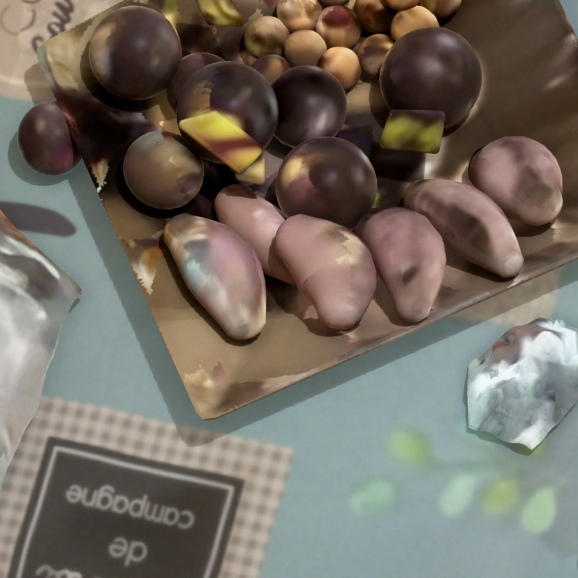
Q1. What's the z-distance of the pinkish sweet potato near (529, 179) from the camera? Answer in a sentence.
A1. From where the picture was taken, the pinkish sweet potato near (529, 179) is about 1.17 metres away.

Q2. depth of the dark purple round fruit near (53, 139)
Answer in a sentence.
A2. From the viewpoint of this photo, the dark purple round fruit near (53, 139) is 1.25 metres away.

Q3. In three-dimensional space, how far apart are the crumpled silver wrapper near (528, 363) and the pinkish sweet potato near (529, 179)? Answer in a sentence.
A3. Measured in 3D, the distance from the crumpled silver wrapper near (528, 363) to the pinkish sweet potato near (529, 179) is 0.10 metres.

Q4. What's the distance to the crumpled silver wrapper near (528, 363) from the camera position? Answer in a sentence.
A4. Along the camera's viewing axis, the crumpled silver wrapper near (528, 363) is 1.16 metres out.

Q5. I want to know how far the dark purple round fruit near (53, 139) is from point (316, 110). Answer in a sentence.
A5. The vector from the dark purple round fruit near (53, 139) to point (316, 110) has a length of 0.16 metres.

Q6. So how far away from us is point (113, 178) in this picture? Answer in a sentence.
A6. Point (113, 178) appears at a camera distance of 1.24 metres.

